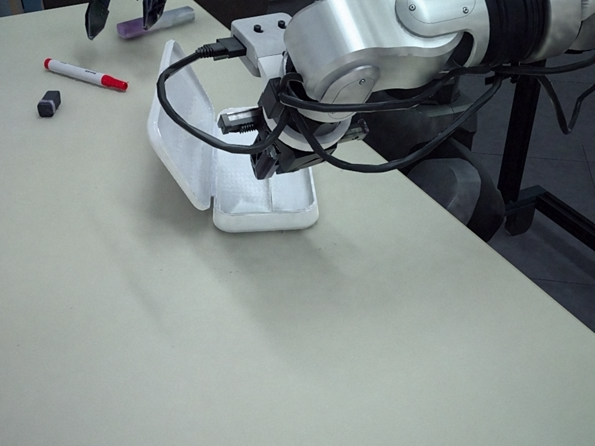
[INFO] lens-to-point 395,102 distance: 42.7 cm
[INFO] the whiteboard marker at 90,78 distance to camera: 83.2 cm
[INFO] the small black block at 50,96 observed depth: 77.4 cm
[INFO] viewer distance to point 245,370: 46.2 cm
